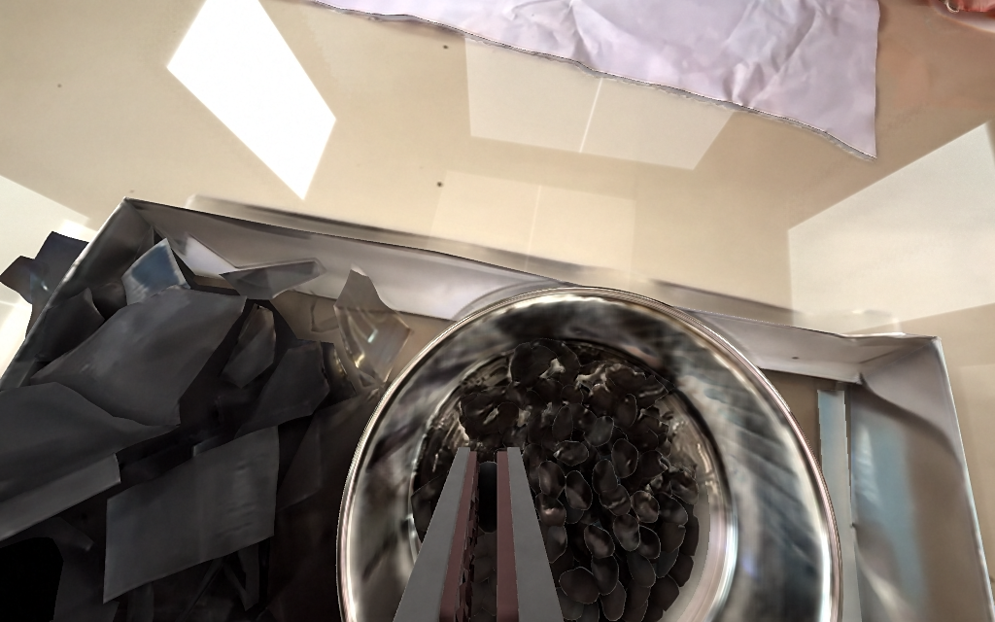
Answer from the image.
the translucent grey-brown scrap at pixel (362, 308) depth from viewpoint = 21.3 centimeters
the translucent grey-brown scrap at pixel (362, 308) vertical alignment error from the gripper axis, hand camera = 5.0 centimeters up
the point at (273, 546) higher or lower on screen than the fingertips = lower
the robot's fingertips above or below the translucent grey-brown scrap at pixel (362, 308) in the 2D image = below
